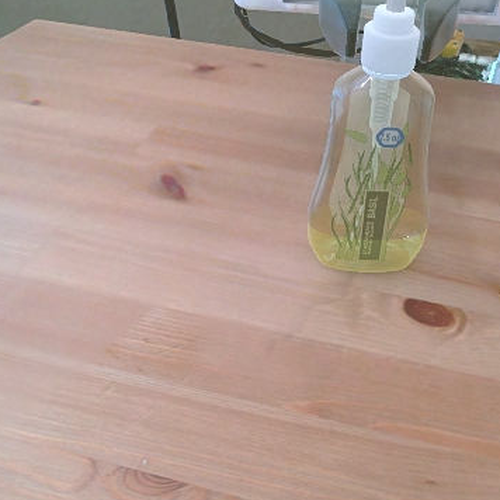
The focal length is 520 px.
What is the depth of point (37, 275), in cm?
32.6
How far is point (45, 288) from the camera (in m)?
0.319
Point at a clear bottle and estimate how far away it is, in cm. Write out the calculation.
Pixel: (371, 219)
Edge pixels: (321, 164), (426, 175)
Span in pixels = √((426 - 321)² + (175 - 164)²) = 106 px
Physical span ≈ 6.0 cm
Distance = focal length · physical span / span in pixels = 520 · 6.0 / 106 = 29.4 cm
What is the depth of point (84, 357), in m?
0.284
